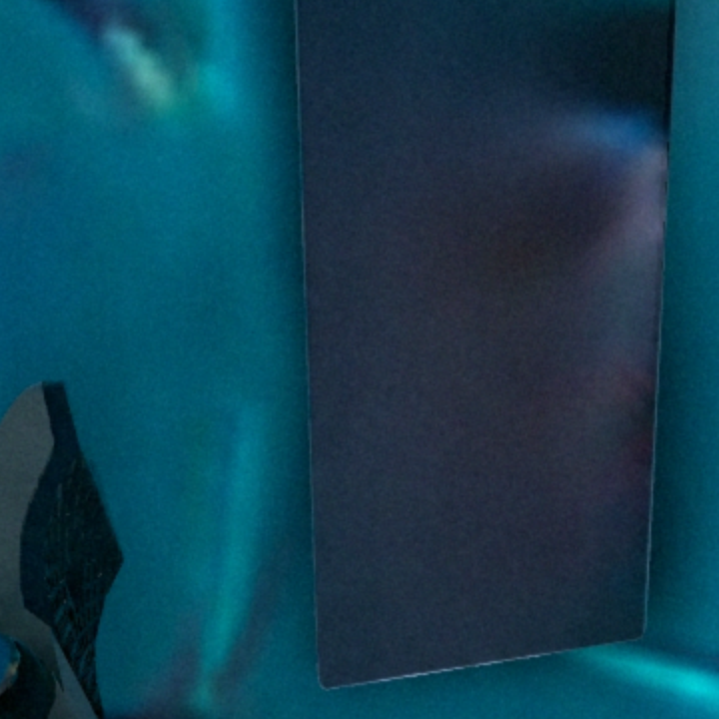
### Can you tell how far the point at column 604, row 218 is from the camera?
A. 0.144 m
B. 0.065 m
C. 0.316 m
A.

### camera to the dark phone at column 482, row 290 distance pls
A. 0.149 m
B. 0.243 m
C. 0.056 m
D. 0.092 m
A.

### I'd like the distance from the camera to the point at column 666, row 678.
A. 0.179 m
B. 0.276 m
A.

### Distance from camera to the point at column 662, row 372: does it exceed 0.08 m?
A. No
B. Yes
B.

